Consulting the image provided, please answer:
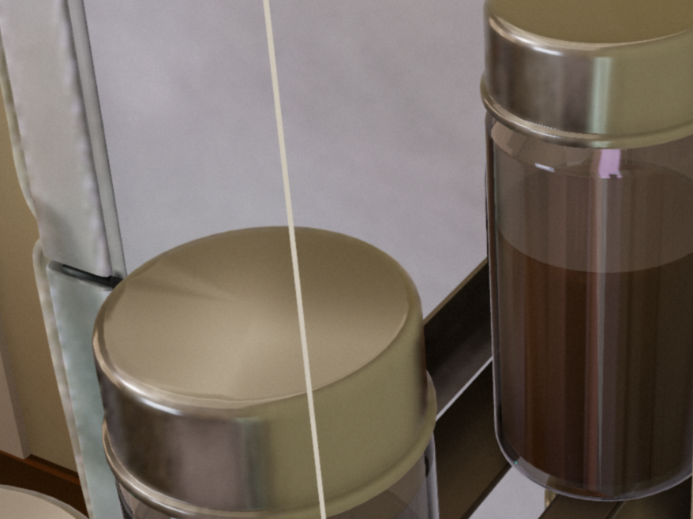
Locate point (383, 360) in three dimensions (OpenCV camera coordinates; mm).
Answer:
(5, 12, 206)

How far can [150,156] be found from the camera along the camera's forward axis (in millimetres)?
1203

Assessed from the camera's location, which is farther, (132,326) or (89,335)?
(89,335)

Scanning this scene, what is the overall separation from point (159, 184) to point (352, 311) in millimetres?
1008

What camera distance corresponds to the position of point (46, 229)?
1.31 meters

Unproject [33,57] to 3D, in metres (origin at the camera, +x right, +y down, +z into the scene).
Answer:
(-0.223, -0.144, 1.222)

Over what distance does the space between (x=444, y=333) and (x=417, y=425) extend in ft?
0.44

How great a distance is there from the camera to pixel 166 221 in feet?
4.03

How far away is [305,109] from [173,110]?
11.6cm

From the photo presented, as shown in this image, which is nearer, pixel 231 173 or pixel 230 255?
pixel 230 255

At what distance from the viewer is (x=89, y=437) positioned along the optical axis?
1423 millimetres

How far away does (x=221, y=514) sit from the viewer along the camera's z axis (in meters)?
0.21

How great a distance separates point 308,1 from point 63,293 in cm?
39.9

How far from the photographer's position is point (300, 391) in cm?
20.2

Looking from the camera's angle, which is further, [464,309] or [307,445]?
[464,309]

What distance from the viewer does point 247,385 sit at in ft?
0.67

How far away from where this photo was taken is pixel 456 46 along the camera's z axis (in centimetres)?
100.2
